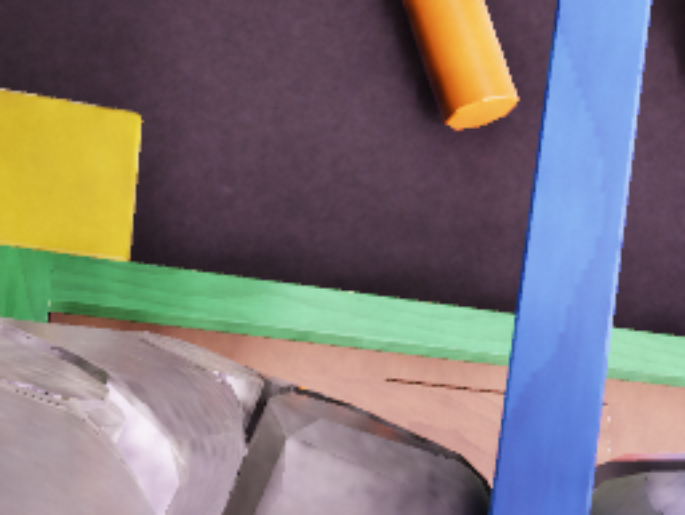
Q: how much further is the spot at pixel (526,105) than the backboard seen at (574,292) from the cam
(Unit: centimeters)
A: Around 27.6 cm deeper.
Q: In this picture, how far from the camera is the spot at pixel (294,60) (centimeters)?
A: The camera is 35.6 cm from the spot at pixel (294,60).
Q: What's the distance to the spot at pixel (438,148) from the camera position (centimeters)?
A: That's 36.1 cm.
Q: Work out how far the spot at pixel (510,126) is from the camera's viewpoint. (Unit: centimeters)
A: Somewhere near 37.1 cm.
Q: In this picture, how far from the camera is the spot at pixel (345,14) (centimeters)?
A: Looks like 36.6 cm.
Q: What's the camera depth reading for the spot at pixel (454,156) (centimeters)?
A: I'd estimate 36.2 cm.
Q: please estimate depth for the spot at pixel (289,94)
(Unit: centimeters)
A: Close to 35.2 cm.
